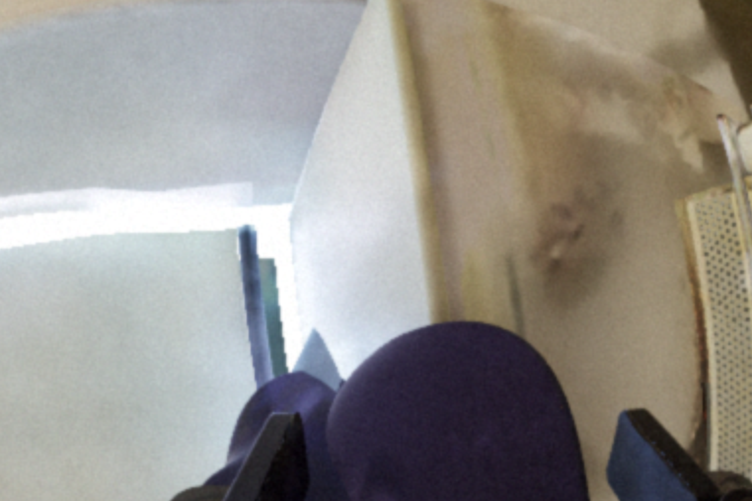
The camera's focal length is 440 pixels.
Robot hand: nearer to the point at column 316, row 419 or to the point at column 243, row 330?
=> The point at column 316, row 419
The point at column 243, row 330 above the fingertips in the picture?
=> Yes
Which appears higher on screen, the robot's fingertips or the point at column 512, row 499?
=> The robot's fingertips
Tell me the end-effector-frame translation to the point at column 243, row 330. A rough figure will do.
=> Left 22 cm, down 10 cm and forward 37 cm
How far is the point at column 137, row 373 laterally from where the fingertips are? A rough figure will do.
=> Left 32 cm
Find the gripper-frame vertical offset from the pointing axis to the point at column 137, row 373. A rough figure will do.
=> Down 12 cm
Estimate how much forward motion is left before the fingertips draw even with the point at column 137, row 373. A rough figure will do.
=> 28 cm
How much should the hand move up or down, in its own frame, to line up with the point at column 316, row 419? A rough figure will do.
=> Down 3 cm
